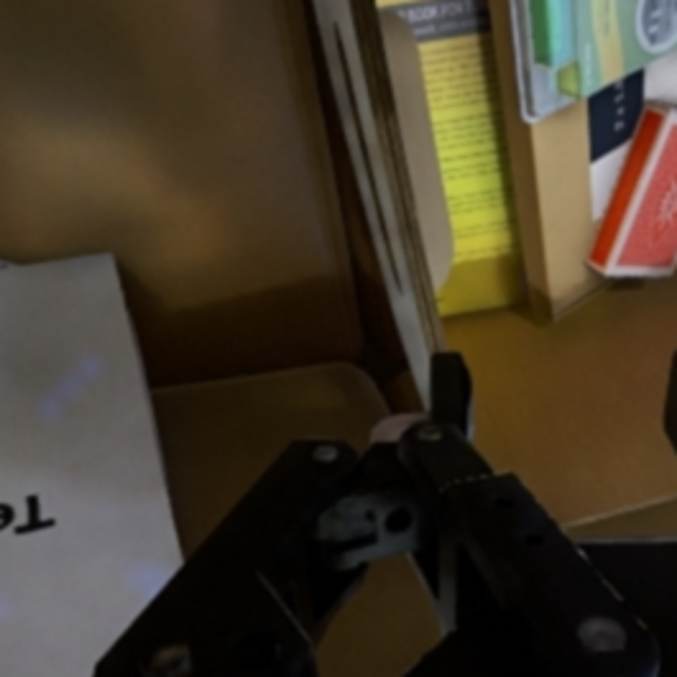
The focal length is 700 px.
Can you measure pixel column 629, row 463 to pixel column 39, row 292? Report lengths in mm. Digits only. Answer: 337
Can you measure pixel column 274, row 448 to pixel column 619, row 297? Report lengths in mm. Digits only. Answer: 246
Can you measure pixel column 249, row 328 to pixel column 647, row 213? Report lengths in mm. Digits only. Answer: 278
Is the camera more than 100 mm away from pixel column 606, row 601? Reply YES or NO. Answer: NO
